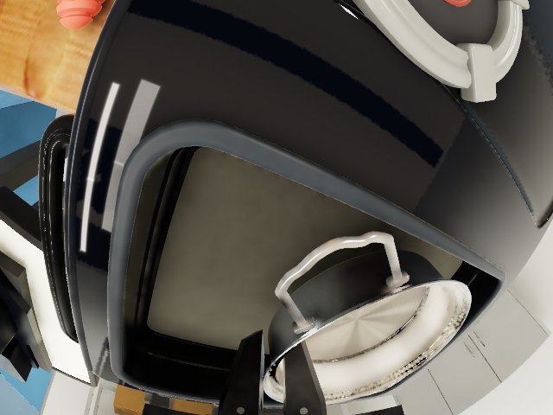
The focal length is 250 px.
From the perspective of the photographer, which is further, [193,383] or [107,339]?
[193,383]

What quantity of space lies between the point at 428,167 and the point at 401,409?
9.0 cm

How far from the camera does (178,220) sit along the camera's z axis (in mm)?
101

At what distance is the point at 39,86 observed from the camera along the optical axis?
68 mm

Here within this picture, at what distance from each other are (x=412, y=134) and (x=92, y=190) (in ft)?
0.291

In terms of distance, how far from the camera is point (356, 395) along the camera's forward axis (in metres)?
0.114

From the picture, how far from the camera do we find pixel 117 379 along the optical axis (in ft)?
0.329

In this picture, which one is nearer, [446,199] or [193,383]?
[446,199]

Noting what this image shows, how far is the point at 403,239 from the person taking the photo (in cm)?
12.6

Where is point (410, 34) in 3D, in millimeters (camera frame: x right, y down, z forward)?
(33, -42, 44)

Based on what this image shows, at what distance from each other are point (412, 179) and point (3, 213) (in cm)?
24.2

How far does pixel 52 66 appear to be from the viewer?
6.6 cm

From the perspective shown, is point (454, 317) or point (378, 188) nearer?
point (378, 188)

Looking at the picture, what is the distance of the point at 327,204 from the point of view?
10.8cm

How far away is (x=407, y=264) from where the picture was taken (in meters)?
0.084

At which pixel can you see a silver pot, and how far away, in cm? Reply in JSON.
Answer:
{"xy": [407, 299], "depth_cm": 11.5}

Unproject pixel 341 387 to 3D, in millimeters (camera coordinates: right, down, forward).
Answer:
(39, 107, 117)

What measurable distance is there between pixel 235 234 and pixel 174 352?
0.096 meters
